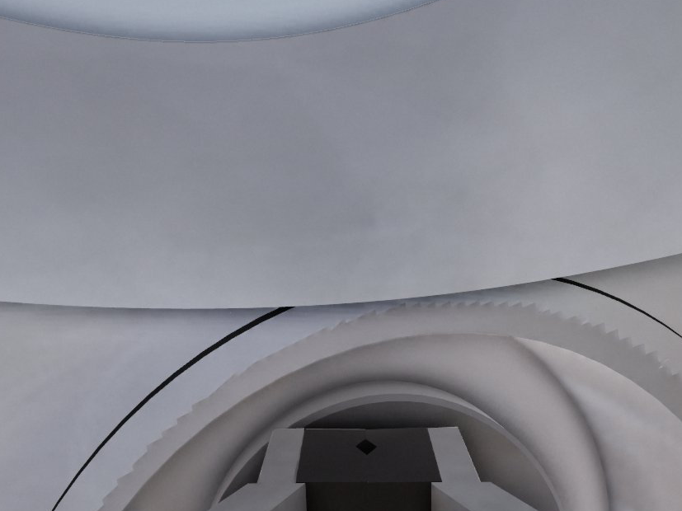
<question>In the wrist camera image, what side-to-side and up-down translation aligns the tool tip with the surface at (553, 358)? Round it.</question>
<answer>3 cm right / 2 cm up.</answer>
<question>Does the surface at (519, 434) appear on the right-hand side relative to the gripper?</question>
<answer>Yes.</answer>
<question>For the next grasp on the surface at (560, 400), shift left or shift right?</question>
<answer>Right.</answer>
